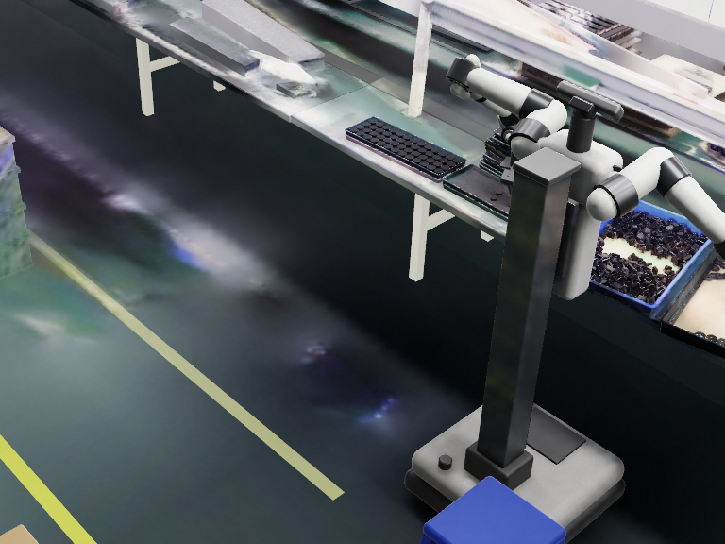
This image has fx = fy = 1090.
Guess how far pixel (116, 24) is from the lens. Answer in cm. Return JSON.
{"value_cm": 436}

What's the depth of the dark grey tray at (475, 179) in this frame? Answer in cm. Return JSON.
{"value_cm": 342}

Give me the range from the camera to the blue bin at (629, 302). Answer in cm. Return JSON.
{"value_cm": 293}

Of pixel (508, 158) and pixel (281, 180), is the latter farther from the camera? Return JSON.
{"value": true}

Pixel (393, 250) is how far from the camera? Answer in cm. Return JSON.
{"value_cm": 443}

Please report the distance between the lens and pixel (614, 357). Answer in cm. Return JSON.
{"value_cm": 392}

